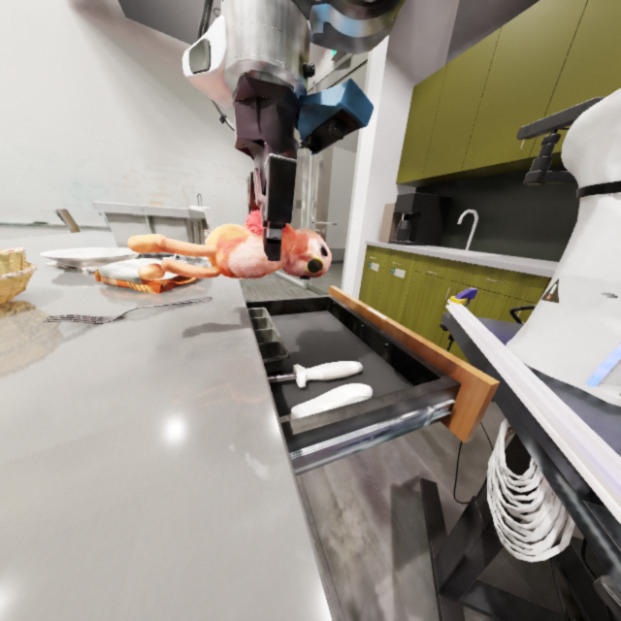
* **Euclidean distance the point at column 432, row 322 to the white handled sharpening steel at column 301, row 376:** 180 centimeters
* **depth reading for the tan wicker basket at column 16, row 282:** 32 centimeters
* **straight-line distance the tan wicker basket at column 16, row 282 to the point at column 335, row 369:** 52 centimeters
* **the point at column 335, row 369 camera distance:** 39 centimeters
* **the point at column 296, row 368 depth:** 39 centimeters
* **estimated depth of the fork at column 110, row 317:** 31 centimeters
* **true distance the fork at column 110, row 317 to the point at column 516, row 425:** 60 centimeters
